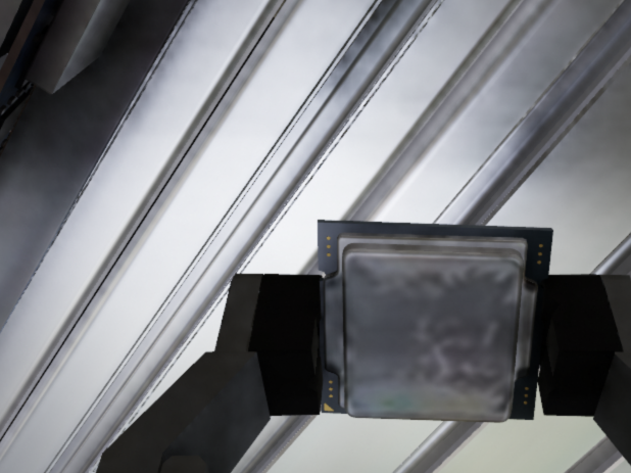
[request] Find the depth of the surface at (537, 360). A rough figure will do.
[reply] Looking through the camera, the surface at (537, 360) is about 5 in away.
[request] Between the surface at (14, 468) and the surface at (557, 322), what's closest to the camera?
[reply] Looking at the surface at (14, 468) and the surface at (557, 322), the camera sits closer to the surface at (557, 322).
[request] distance camera the surface at (430, 77)
A rough figure will do.
[reply] The distance from the camera to the surface at (430, 77) is 6 in.
[request] From the silver cpu chip at (470, 286), how far is the surface at (235, 245)? A rough figure will do.
[reply] Straight-line distance, the silver cpu chip at (470, 286) to the surface at (235, 245): 3 in.
[request] I need to know if the silver cpu chip at (470, 286) is closer than 2 in to the camera. (Y/N)
[reply] N
[request] Is the surface at (471, 115) nearer to the camera than the surface at (332, 424), or the other way round?
[reply] Checking the surface at (332, 424) against the surface at (471, 115), the one with less depth is the surface at (471, 115).
